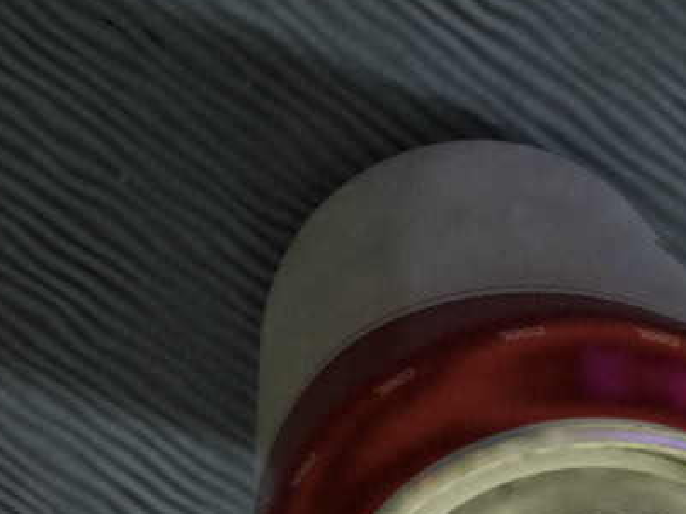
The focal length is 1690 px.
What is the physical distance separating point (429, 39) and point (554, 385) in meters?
0.11

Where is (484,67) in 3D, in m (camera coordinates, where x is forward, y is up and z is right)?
(0.261, 0.029, 0.021)

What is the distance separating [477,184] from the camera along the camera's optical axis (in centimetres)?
22.0

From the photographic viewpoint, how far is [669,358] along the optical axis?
16.0cm

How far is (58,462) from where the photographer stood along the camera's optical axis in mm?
275

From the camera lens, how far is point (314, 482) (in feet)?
0.53

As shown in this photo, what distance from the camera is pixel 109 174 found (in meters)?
0.26

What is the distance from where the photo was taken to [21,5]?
10.09 inches

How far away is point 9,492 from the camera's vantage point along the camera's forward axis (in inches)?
10.85

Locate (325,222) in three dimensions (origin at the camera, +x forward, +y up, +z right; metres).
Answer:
(0.239, 0.005, -0.002)

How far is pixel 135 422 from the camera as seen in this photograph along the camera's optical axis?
273mm

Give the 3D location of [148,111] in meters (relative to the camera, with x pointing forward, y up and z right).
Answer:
(0.261, 0.022, -0.030)

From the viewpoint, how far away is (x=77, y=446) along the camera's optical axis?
0.899 feet
